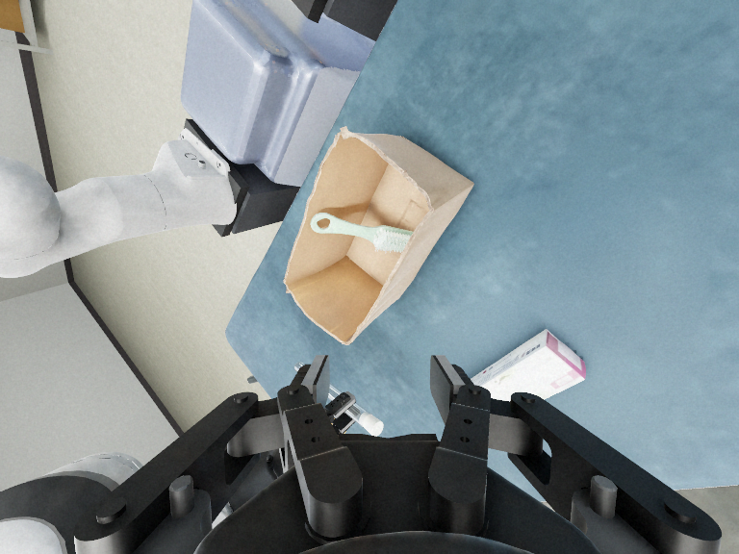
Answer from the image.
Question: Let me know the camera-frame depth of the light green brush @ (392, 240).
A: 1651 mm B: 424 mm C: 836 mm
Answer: B

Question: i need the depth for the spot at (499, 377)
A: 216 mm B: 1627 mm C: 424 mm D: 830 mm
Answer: C

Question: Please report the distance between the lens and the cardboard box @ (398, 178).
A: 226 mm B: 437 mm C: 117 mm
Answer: B

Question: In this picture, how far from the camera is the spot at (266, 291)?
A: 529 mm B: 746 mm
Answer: B

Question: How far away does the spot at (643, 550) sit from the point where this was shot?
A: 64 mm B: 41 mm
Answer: A

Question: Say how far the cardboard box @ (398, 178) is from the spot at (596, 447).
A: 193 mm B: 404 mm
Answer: B

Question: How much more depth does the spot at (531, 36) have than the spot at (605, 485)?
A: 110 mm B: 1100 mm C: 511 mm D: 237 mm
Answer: D

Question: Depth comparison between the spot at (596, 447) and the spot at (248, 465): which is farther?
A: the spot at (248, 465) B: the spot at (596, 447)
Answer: A

